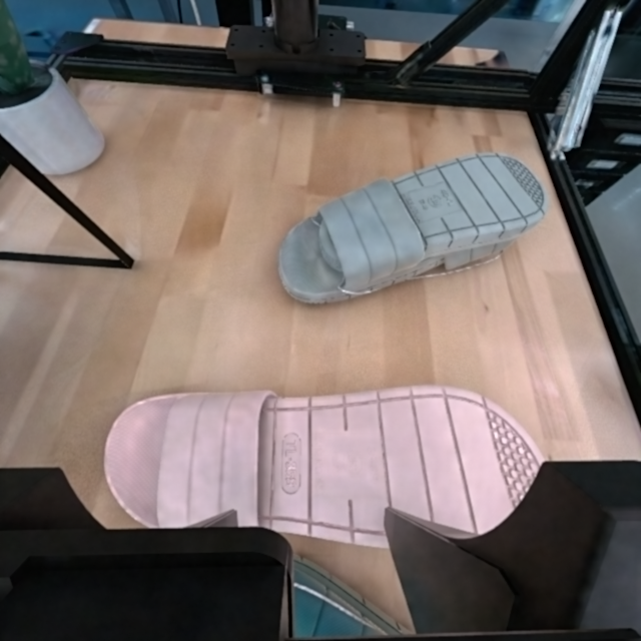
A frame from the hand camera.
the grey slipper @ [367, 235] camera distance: 24 centimetres
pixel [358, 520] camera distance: 16 centimetres
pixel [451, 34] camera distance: 34 centimetres
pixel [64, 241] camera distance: 30 centimetres
